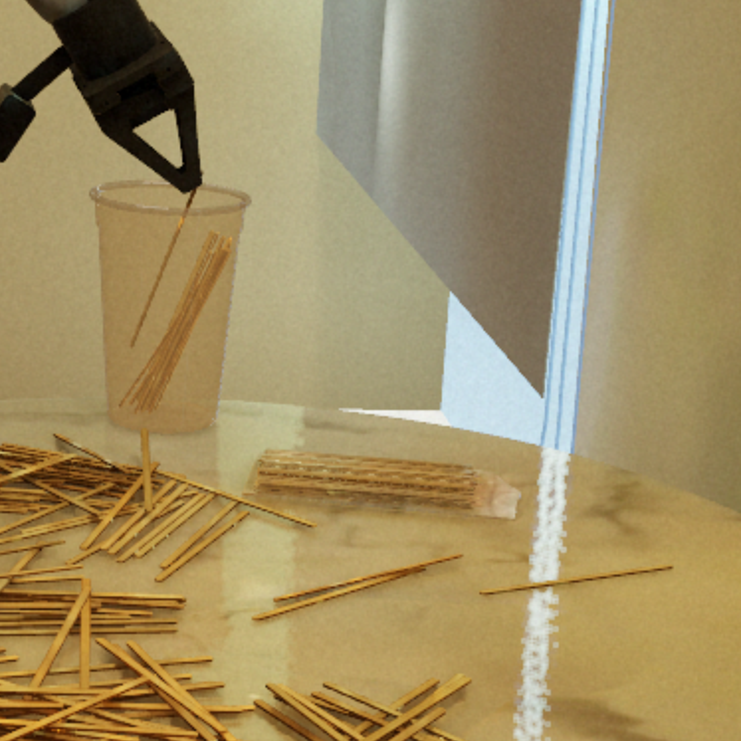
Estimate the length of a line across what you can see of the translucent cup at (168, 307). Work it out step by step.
Real span ≈ 8.8 cm
Opposite edges: (101, 307), (231, 307)
Apparent span = 231 - 101 = 130 px
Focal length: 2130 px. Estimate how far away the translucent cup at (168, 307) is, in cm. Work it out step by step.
Distance = focal length · real span / apparent span = 2130 · 8.8 / 130 = 144.2 cm
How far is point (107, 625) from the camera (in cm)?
111.9
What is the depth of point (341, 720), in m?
1.017
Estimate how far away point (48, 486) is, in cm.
130.6
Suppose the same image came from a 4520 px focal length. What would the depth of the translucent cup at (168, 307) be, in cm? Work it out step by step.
Distance = focal length · real span / apparent span = 4520 · 8.8 / 130 = 306.0 cm
